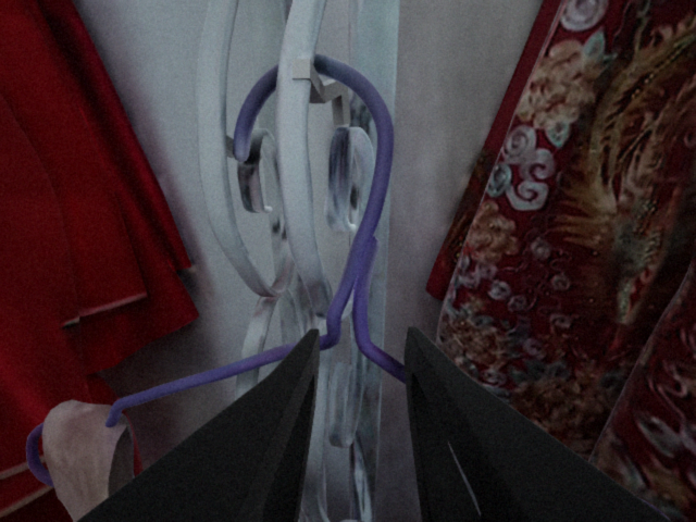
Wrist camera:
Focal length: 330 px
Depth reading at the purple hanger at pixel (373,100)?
0.097 m

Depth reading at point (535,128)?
0.245 m

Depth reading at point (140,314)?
0.458 m

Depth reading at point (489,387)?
0.341 m

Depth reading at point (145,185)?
0.410 m

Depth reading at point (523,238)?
0.279 m

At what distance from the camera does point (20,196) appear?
0.289 m

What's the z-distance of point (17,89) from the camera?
0.309 m

